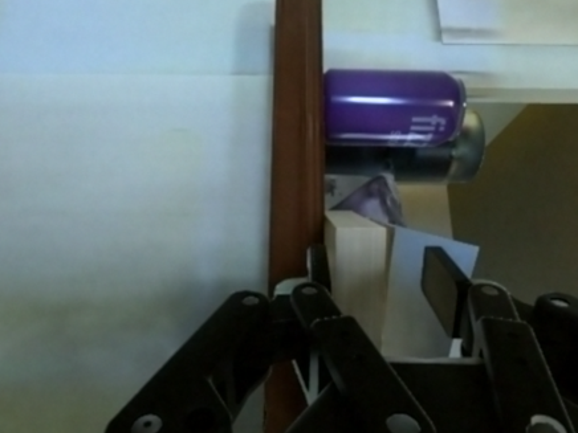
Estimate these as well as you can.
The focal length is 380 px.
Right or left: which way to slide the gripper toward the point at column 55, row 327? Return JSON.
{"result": "left"}
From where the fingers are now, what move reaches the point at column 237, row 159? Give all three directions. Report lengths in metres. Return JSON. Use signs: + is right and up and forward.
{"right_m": -0.092, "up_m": 0.011, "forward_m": 0.190}
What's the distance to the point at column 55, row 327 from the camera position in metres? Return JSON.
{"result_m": 0.302}
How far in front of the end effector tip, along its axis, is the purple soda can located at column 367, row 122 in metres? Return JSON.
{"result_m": 0.169}
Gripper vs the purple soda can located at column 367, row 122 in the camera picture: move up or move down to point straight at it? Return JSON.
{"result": "up"}
